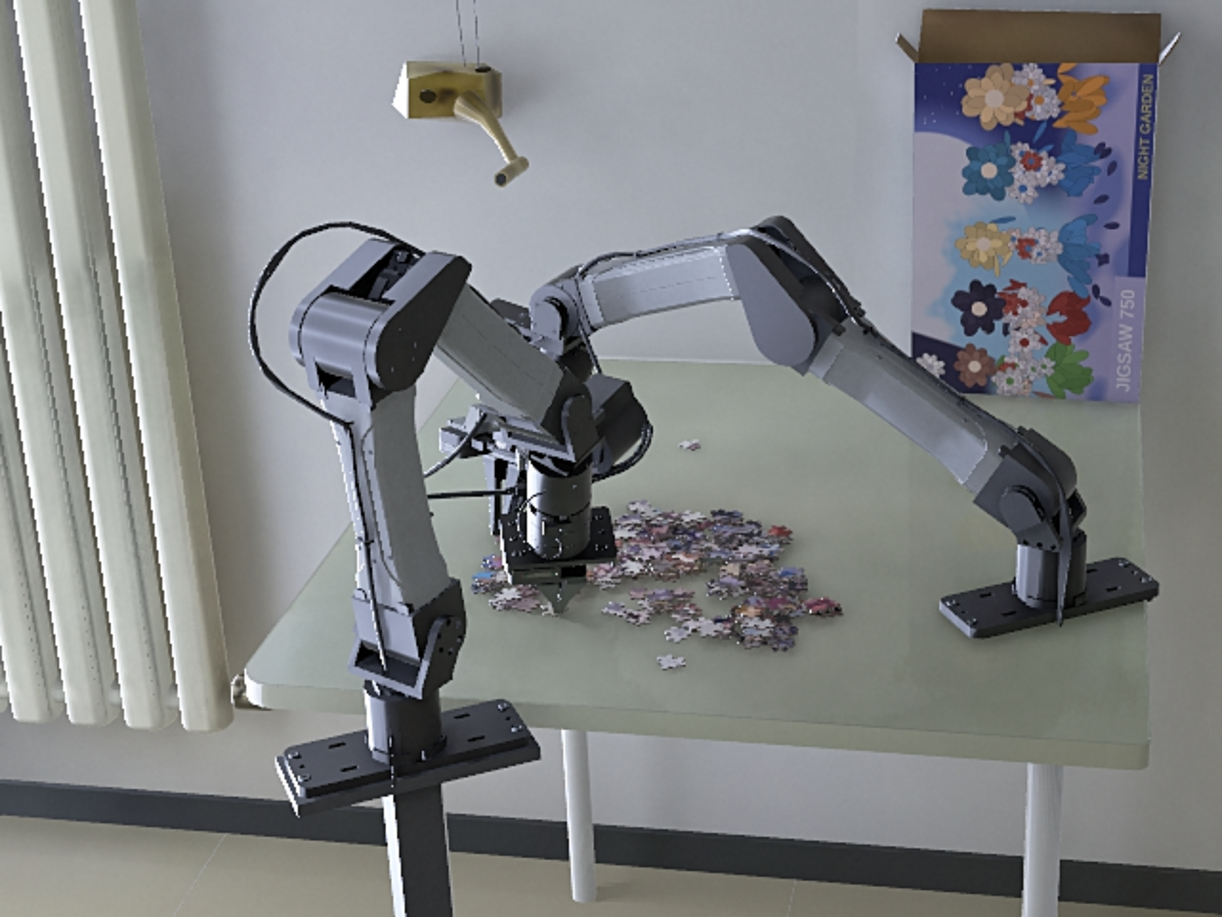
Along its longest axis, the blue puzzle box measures 0.43 meters.
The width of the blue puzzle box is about 0.26 meters.
